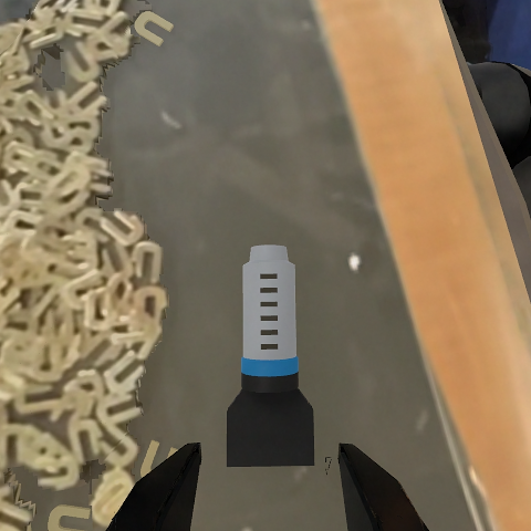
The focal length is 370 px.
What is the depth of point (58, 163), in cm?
10.7
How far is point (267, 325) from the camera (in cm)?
9.5
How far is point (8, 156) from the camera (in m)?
0.106
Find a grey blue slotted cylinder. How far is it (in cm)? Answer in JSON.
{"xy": [262, 415], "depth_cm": 9.8}
